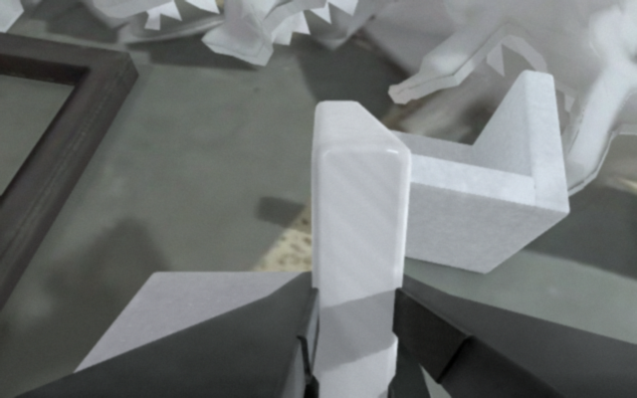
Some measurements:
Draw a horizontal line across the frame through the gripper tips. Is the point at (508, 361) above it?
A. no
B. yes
A
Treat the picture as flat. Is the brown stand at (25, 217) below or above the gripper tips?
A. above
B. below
A
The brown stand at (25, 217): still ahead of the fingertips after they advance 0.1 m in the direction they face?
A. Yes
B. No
A
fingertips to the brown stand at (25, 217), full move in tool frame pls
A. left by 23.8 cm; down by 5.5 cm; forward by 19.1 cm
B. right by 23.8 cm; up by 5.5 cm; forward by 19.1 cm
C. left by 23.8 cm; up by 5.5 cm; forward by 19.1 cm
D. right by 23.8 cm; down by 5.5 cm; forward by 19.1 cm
A
